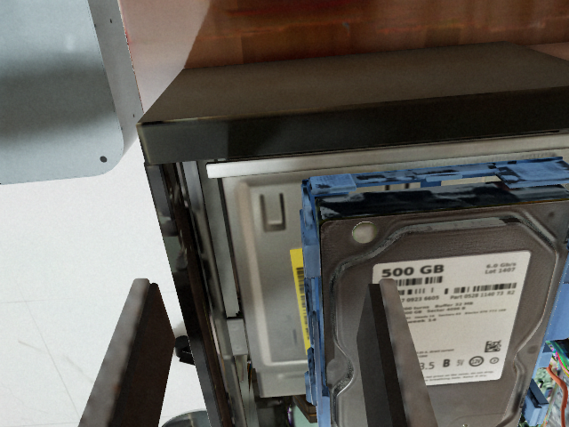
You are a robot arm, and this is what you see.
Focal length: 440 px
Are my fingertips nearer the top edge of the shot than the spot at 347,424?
Yes.
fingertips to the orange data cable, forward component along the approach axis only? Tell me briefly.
Roughly 3 inches ahead of the tips.
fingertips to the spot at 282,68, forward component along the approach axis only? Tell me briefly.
Roughly 6 inches ahead of the tips.
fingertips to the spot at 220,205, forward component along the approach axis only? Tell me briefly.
Roughly 6 inches ahead of the tips.
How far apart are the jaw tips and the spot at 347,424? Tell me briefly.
5 inches in a straight line.
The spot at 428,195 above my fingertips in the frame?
Yes.
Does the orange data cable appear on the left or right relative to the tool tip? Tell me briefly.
Right, that's it.
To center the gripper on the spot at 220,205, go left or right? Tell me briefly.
From what I can see, left.
